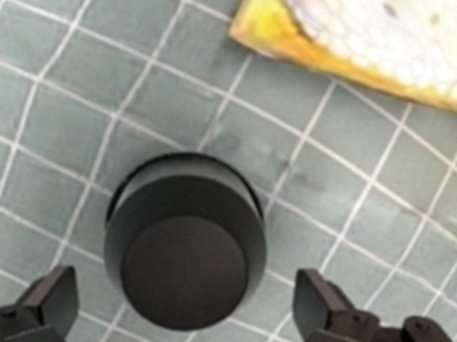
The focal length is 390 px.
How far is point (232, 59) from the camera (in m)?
0.190
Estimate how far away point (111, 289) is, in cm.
22.7
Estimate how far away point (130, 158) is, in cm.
20.5
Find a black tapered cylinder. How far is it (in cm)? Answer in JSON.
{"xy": [197, 242], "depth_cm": 14.1}
